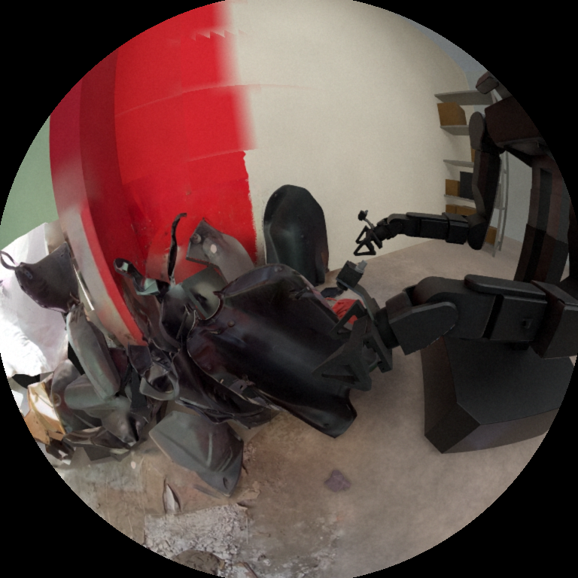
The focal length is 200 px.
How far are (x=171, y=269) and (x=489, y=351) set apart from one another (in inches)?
45.74

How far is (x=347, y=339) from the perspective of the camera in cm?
67.1

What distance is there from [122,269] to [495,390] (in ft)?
3.86

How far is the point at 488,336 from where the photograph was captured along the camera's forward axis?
167mm

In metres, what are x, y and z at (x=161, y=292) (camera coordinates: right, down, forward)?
(-0.531, 0.014, 0.735)

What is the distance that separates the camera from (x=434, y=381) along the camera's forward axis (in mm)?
457

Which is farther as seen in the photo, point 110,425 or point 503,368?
point 110,425

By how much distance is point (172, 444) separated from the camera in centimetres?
37.0

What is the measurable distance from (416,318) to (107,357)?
2.716ft

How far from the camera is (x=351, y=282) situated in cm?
23.5

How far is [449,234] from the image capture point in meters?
0.51

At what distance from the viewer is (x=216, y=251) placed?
0.78 meters

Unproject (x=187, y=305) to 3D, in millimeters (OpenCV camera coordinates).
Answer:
(-420, 67, 768)

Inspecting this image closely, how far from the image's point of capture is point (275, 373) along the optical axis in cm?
61.1

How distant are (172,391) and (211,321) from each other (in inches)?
14.95

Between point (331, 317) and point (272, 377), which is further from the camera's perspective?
point (331, 317)

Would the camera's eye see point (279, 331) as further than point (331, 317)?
Yes

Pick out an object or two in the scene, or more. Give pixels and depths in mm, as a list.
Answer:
- grey creased panel (199,444): 382 mm
- grey bent panel (216,241): 792 mm
- black panel (307,253): 1178 mm
